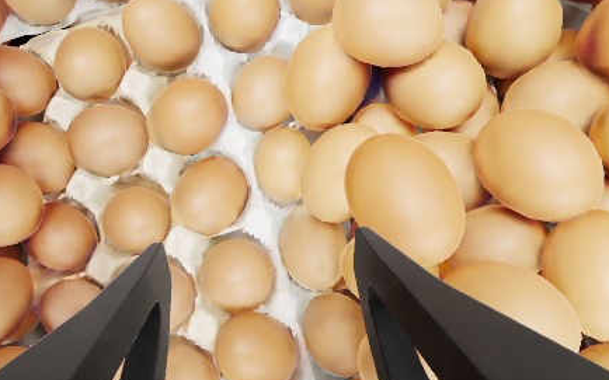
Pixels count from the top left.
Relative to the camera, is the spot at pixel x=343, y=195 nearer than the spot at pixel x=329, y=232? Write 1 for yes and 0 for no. 1
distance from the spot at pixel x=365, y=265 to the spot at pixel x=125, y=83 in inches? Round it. 8
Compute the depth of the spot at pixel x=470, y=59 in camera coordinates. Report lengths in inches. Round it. 8
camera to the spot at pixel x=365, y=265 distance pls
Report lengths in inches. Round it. 4
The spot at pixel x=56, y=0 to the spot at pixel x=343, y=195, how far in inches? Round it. 8
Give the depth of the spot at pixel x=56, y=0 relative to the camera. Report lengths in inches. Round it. 10
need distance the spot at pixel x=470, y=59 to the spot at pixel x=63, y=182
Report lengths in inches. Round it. 9
